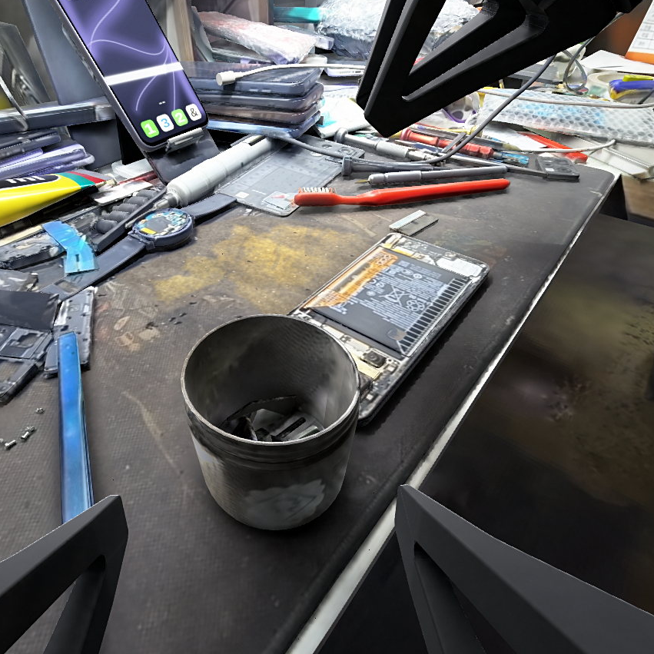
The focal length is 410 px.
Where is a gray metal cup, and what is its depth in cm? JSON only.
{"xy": [255, 358], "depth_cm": 16.5}
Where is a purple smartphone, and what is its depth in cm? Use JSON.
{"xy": [104, 15], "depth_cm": 30.7}
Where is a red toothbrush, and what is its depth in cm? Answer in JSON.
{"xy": [433, 192], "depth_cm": 33.4}
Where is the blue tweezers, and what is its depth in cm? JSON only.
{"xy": [74, 480], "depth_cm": 15.6}
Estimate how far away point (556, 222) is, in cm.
31.7
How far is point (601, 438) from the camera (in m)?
1.271
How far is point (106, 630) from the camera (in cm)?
13.3
